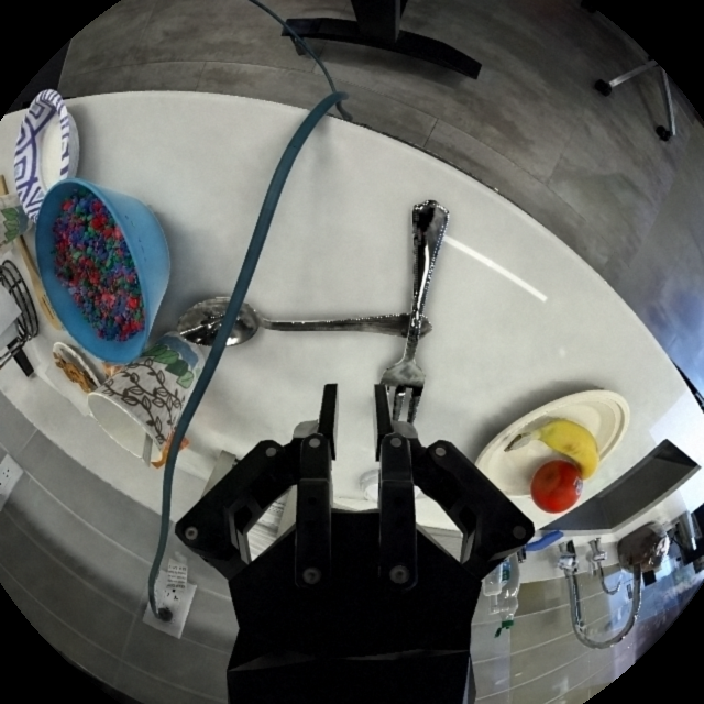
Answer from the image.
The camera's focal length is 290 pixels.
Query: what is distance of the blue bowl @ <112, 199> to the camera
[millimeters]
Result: 131 mm
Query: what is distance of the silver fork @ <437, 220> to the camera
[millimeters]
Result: 177 mm
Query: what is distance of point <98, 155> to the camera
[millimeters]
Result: 155 mm
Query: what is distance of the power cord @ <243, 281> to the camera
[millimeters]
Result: 159 mm
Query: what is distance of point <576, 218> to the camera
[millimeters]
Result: 817 mm
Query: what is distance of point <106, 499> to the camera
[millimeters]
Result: 360 mm
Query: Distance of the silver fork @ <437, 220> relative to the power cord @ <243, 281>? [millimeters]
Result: 131 mm
